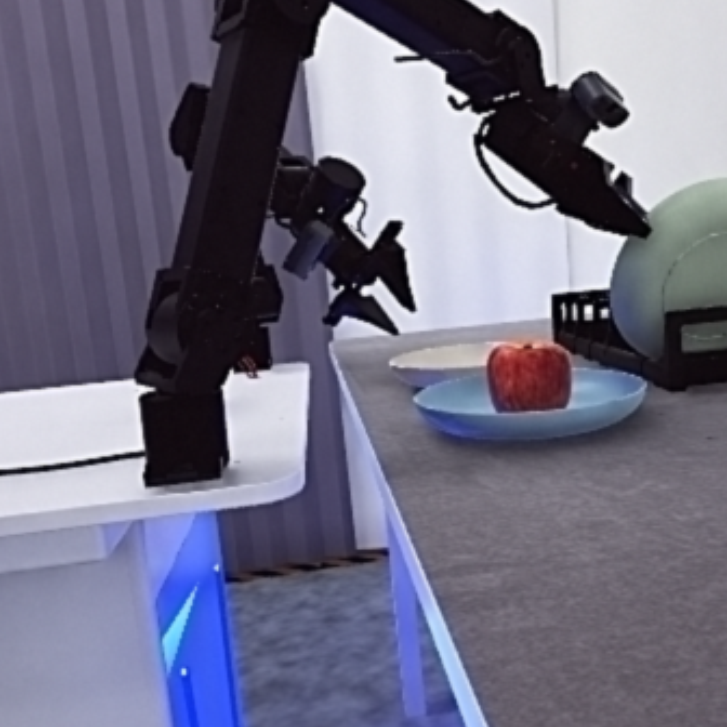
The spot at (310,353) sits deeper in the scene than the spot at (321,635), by 33 cm.
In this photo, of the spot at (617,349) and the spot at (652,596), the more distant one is the spot at (617,349).
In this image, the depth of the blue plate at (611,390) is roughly 69 cm.
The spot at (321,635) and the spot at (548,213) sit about 135 cm from each other.
